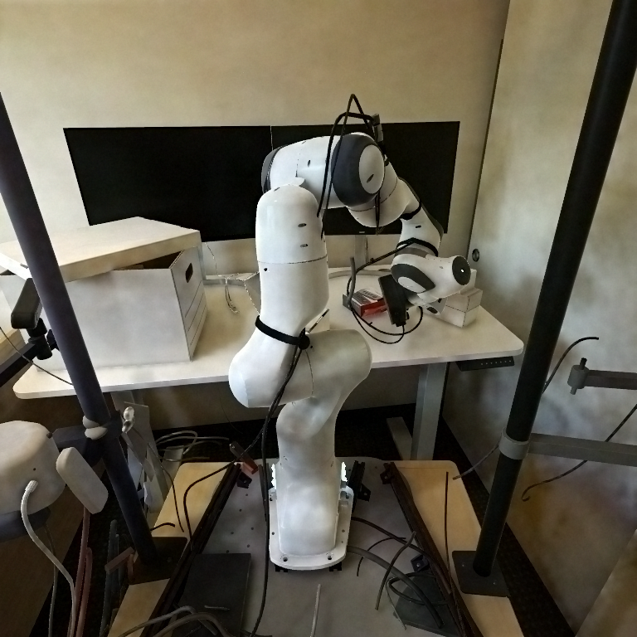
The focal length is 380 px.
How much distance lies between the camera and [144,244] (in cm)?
95.2

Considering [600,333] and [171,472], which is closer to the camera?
[600,333]

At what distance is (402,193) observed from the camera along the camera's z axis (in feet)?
2.433

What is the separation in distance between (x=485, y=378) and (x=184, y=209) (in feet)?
4.527

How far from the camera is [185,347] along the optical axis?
1.006m

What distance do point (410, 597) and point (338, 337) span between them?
0.453 meters

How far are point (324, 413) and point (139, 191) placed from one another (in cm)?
99.4

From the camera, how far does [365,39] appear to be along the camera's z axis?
131.6 cm

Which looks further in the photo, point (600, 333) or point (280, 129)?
point (280, 129)

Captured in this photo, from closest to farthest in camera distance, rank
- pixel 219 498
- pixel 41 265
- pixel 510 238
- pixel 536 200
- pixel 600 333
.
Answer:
pixel 41 265 < pixel 219 498 < pixel 600 333 < pixel 536 200 < pixel 510 238

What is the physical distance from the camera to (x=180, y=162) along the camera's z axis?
4.040ft

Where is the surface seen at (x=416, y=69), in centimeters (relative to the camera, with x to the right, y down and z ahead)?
(35.2, -89.4, 137.6)

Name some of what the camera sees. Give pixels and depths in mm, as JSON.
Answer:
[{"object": "white storage box lid", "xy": [97, 253], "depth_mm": 888}]

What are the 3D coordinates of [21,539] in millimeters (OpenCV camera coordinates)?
(-806, 601, 1042)

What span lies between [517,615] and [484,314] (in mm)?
1022

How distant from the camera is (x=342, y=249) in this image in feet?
5.405

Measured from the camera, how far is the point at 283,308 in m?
0.584

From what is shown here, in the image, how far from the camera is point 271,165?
24.84 inches
